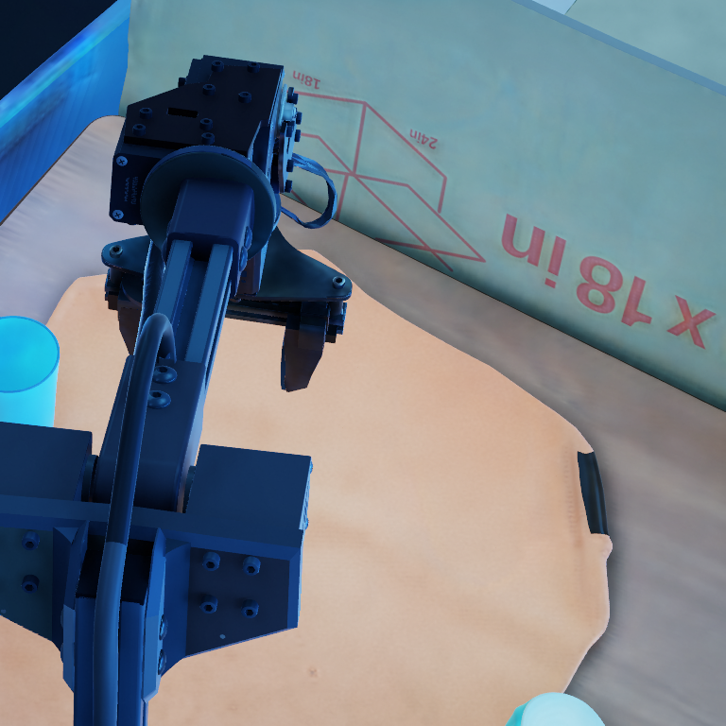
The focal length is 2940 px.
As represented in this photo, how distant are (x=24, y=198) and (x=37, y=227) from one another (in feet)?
0.063

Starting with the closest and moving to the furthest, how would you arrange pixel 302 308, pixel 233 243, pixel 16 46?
pixel 233 243 < pixel 302 308 < pixel 16 46

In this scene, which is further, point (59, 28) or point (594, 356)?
point (59, 28)

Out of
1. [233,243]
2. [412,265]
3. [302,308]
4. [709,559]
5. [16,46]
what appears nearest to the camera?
[233,243]

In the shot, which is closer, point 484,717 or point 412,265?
point 484,717

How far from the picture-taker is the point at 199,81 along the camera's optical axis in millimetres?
1080

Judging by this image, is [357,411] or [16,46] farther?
[16,46]

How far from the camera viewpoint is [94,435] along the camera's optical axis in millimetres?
1320

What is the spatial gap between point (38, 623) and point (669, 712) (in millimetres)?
439

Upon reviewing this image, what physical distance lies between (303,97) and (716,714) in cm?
35.0

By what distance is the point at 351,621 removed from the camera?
1265 mm

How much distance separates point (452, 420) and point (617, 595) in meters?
0.115

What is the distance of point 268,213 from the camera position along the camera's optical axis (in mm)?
1031

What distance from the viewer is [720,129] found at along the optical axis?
49.34 inches

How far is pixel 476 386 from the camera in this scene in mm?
1344

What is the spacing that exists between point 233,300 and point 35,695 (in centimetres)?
19.3

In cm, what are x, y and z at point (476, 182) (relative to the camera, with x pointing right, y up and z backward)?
(5.2, 8.3, -134.8)

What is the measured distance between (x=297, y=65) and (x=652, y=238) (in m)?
0.188

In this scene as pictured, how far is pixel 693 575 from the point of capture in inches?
50.72

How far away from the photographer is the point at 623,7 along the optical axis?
1.463 m

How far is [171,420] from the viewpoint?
2.957 feet

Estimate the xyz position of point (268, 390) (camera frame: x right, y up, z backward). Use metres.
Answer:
(-0.043, -0.013, -1.339)

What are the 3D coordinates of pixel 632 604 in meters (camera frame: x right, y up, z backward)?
(0.117, -0.105, -1.278)
